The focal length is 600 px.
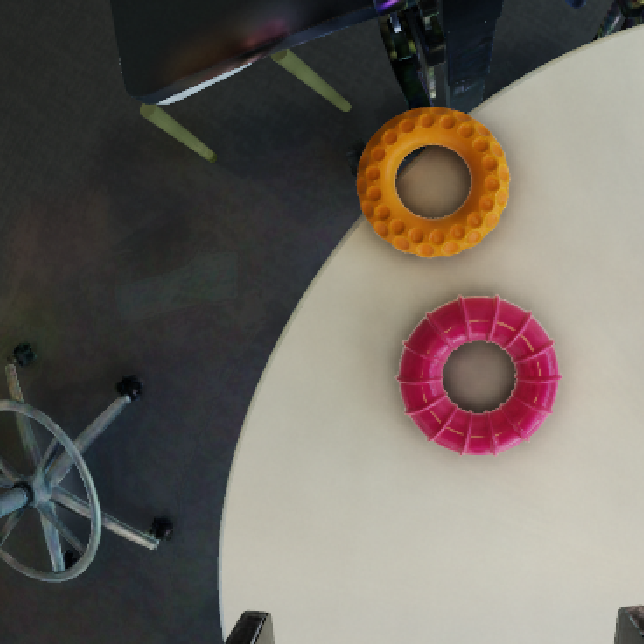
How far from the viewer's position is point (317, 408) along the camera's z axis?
0.373 metres

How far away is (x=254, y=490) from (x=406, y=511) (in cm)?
10.2

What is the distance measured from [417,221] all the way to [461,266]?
41mm

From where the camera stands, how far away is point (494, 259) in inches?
13.45

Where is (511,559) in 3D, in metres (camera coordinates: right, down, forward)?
(0.119, 0.155, 0.352)

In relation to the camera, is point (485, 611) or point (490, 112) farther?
point (485, 611)

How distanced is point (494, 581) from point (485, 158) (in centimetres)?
26.7

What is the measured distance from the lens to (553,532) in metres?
0.345

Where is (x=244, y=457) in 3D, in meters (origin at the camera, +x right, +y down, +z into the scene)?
(-0.052, 0.089, 0.387)

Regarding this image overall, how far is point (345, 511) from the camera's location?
1.228 ft

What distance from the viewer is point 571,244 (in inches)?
13.00

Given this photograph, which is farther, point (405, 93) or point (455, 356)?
point (405, 93)

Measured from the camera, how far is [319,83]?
118.2 cm

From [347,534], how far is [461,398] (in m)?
0.118

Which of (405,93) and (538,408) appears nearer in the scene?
(538,408)

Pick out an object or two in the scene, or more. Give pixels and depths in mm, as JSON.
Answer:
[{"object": "pink ring", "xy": [412, 380], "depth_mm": 330}, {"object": "orange ring", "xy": [475, 151], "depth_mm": 318}]

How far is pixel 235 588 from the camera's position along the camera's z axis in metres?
0.398

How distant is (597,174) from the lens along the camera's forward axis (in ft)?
1.060
